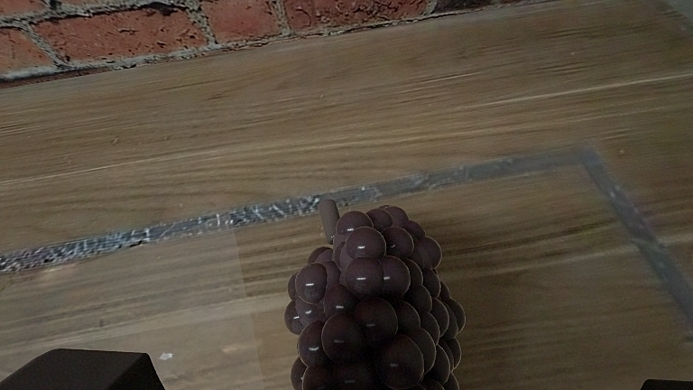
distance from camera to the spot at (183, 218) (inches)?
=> Approximately 11 in
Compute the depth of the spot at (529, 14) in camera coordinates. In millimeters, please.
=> Approximately 391 mm
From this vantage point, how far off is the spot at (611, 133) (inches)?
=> Approximately 11 in
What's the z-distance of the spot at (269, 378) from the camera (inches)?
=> Approximately 8 in
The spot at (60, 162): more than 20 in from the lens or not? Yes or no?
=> No
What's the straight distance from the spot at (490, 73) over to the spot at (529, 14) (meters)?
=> Approximately 0.14 m
